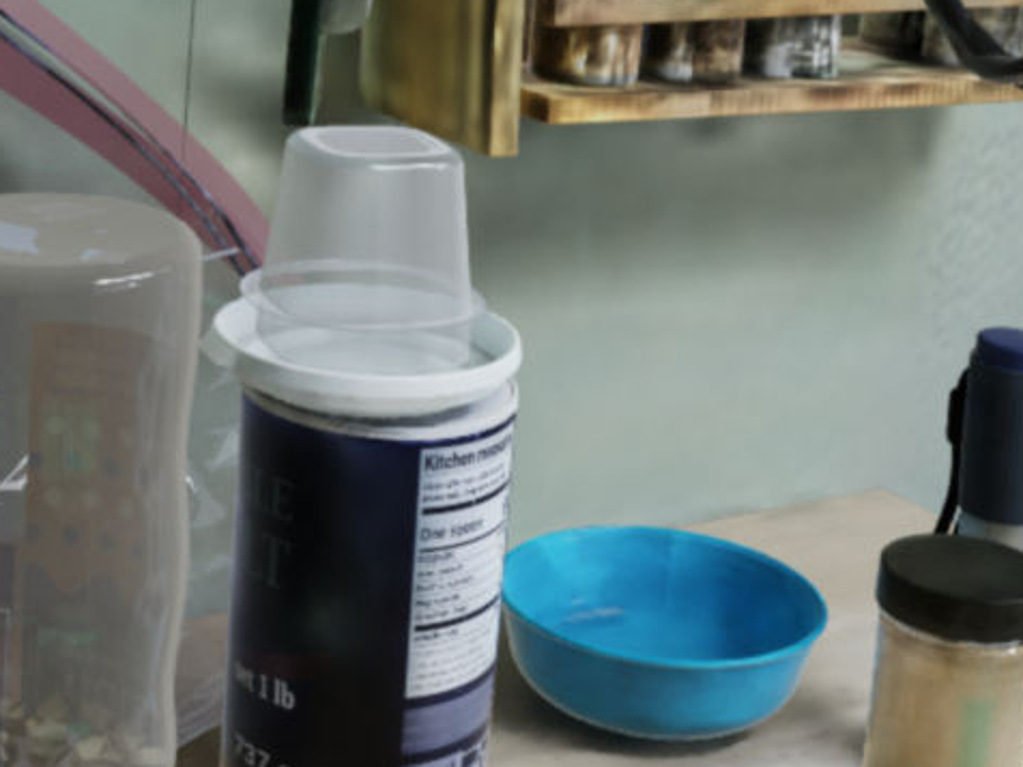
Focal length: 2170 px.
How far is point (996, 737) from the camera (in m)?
0.62
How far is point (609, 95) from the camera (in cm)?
76.2
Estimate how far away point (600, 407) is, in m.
0.92
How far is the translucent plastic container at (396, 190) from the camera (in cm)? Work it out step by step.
Real size ≈ 6.1 cm
Edges: (266, 250), (467, 250)
Size in the image = 467 - 266 = 201 px
Distance from the camera = focal length * real size / size in the image = 2170 * 6.1 / 201 = 65.9 cm
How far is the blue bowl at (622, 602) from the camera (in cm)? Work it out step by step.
Real size ≈ 11.0 cm
Edges: (507, 633), (820, 633)
Size in the image = 820 - 507 = 313 px
Distance from the camera = focal length * real size / size in the image = 2170 * 11.0 / 313 = 76.3 cm
